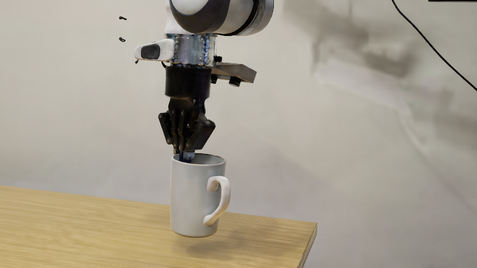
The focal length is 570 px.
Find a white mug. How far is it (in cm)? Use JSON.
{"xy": [192, 186], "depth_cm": 89.0}
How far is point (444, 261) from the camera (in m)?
1.249
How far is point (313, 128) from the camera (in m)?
1.284
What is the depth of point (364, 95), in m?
1.247
